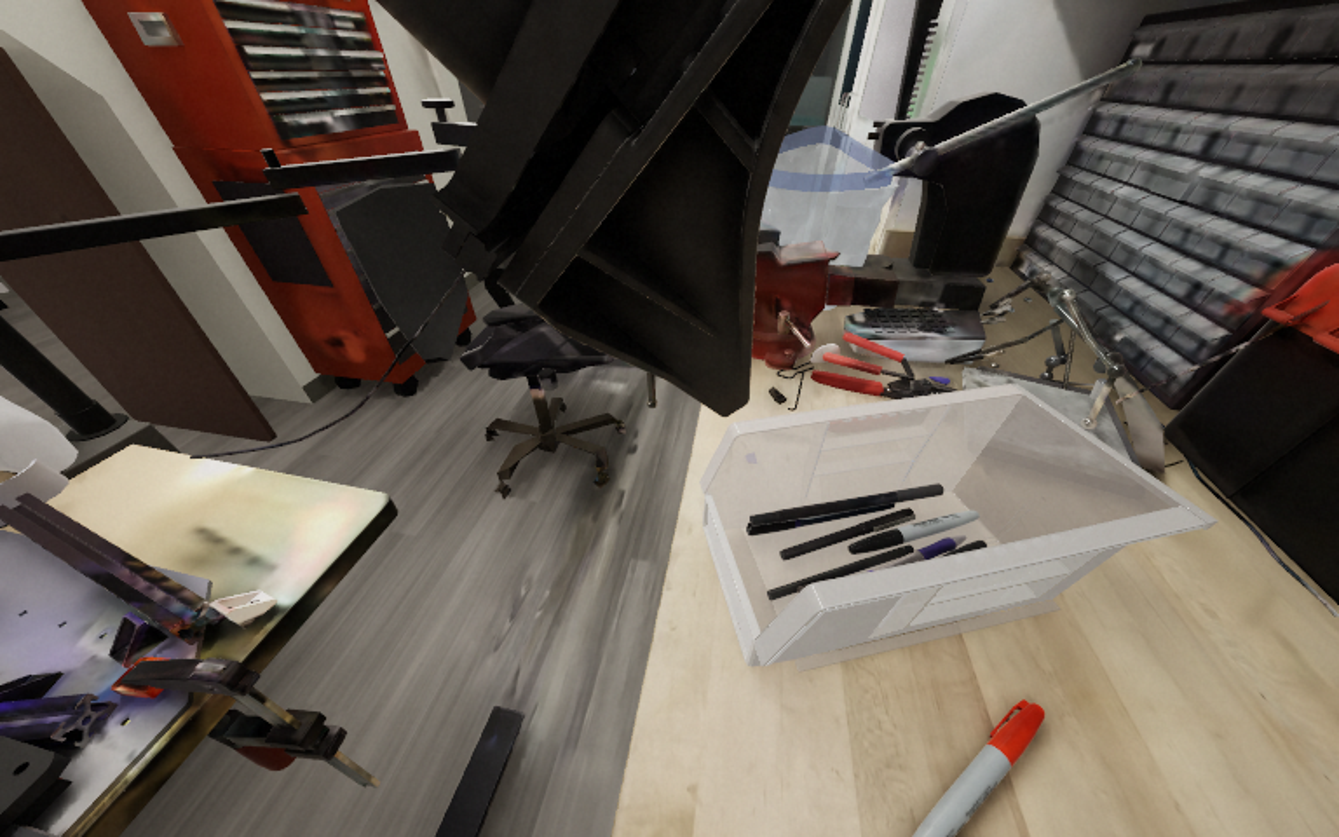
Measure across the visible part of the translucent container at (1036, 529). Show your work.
Actual size ≈ 29.6 cm
Edges: (713, 560), (1131, 460)
Apparent size = √((1131 − 713)² + (560 − 460)²) = 430 px
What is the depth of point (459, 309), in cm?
142.8
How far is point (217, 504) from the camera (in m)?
0.427
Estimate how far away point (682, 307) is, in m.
0.117
